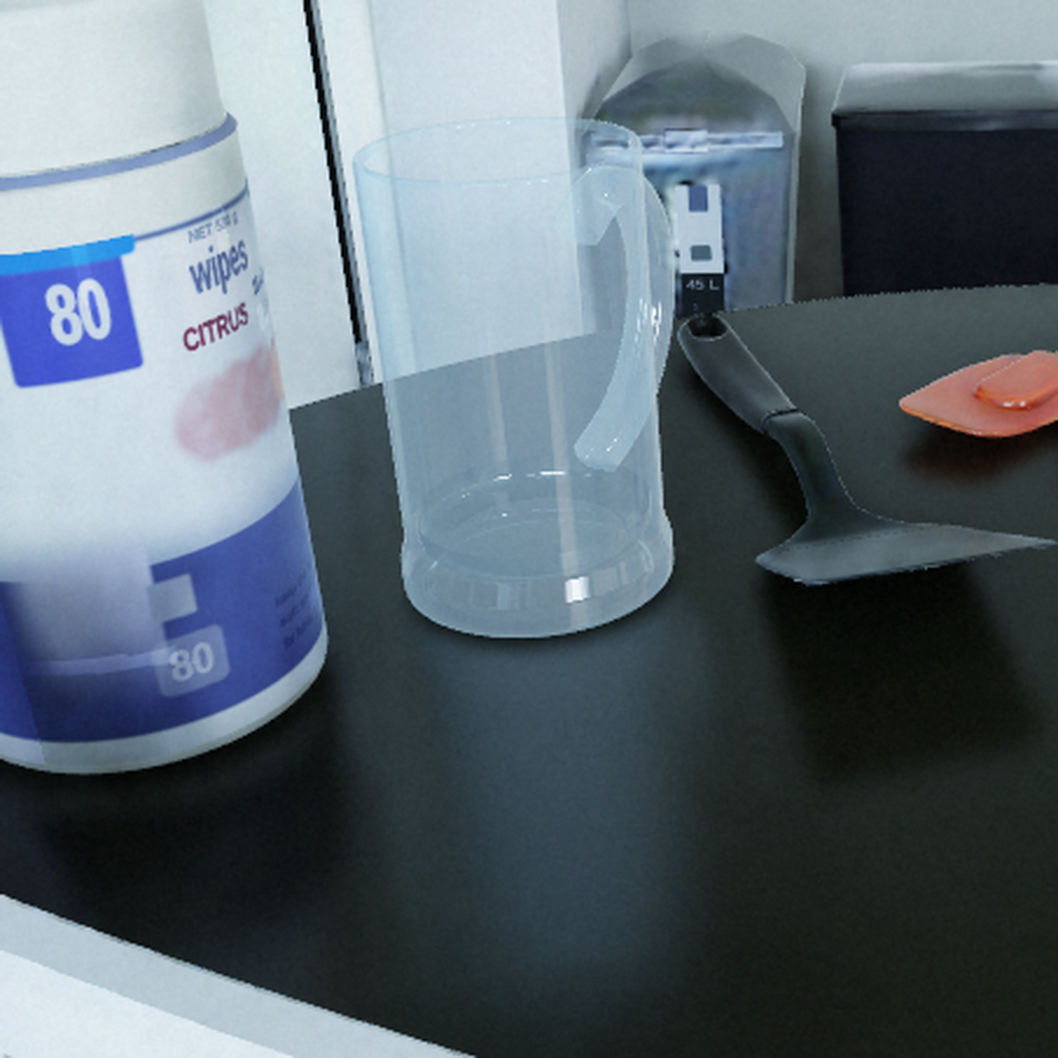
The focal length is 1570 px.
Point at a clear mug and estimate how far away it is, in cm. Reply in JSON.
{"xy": [498, 286], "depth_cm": 46.1}
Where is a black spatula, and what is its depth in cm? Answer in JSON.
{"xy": [839, 550], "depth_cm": 53.7}
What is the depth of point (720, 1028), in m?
0.35
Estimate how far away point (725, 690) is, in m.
0.48
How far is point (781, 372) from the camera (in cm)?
72.4
